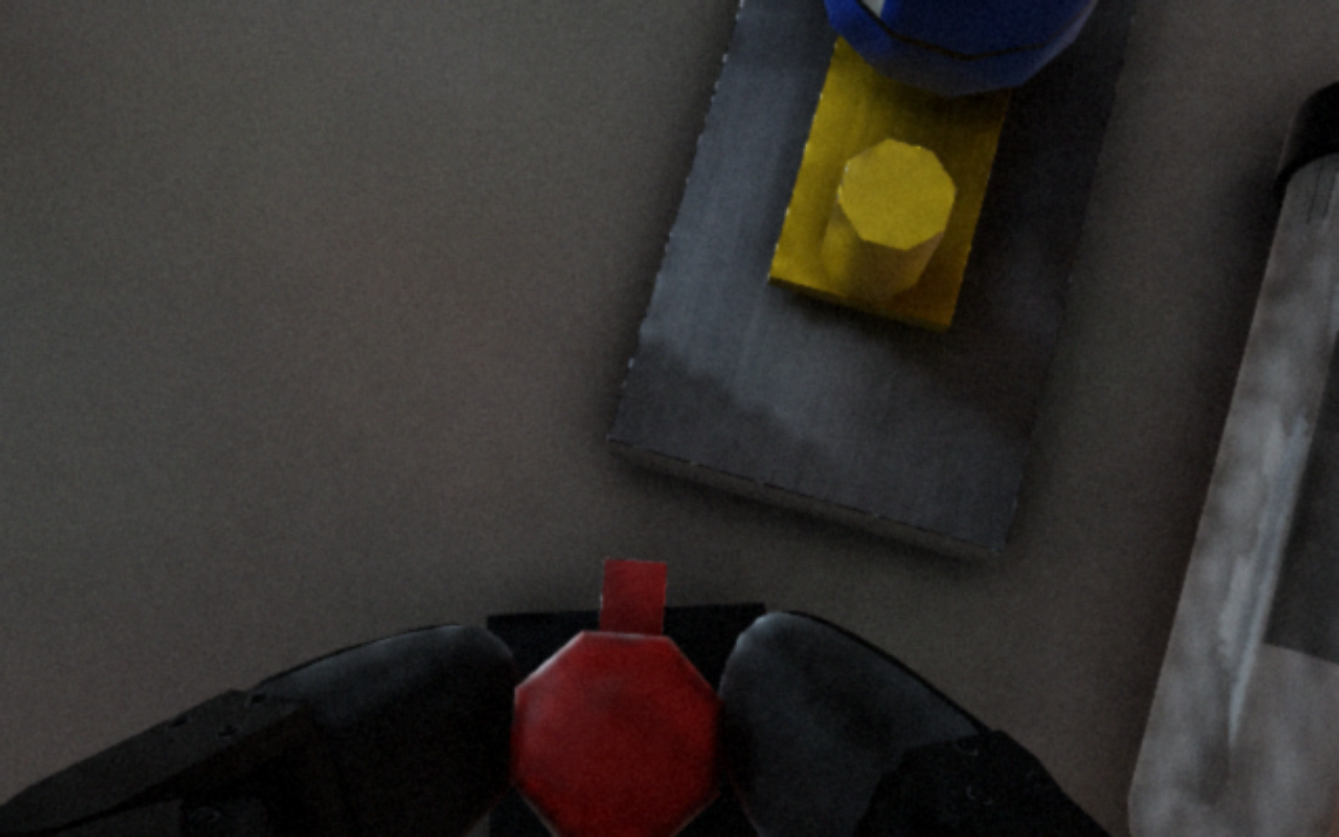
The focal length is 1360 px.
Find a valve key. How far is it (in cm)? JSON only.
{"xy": [616, 743], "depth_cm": 13.8}
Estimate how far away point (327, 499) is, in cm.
25.1
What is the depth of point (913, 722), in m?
0.132
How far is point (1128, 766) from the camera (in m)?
0.240
